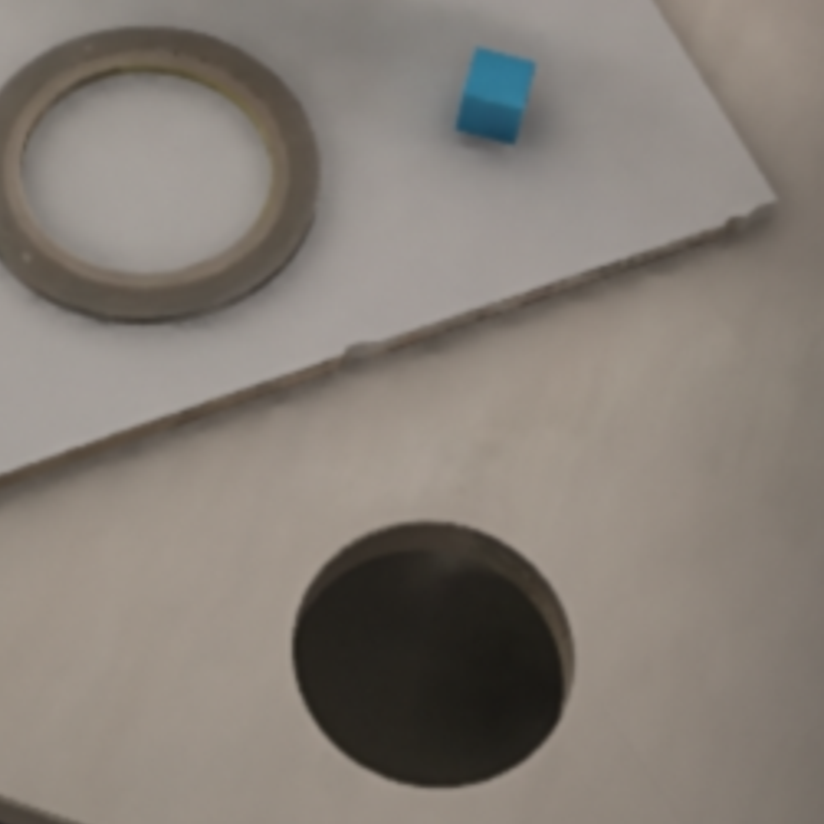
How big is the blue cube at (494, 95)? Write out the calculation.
Physical span ≈ 2.7 cm
Edge pixels: (484, 137), (505, 54)
Span in the image = sqrt((505 - 484)^2 + (137 - 54)^2) = 86 px
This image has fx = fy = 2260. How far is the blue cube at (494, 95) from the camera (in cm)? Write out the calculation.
Depth = focal length * physical span / span in the image = 2260 * 2.7 / 86 = 71.0 cm
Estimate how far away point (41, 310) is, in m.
0.667
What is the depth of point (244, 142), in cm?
70.9
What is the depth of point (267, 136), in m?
0.705
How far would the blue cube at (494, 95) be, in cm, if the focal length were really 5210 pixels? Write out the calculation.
Depth = focal length * physical span / span in the image = 5210 * 2.7 / 86 = 163.6 cm
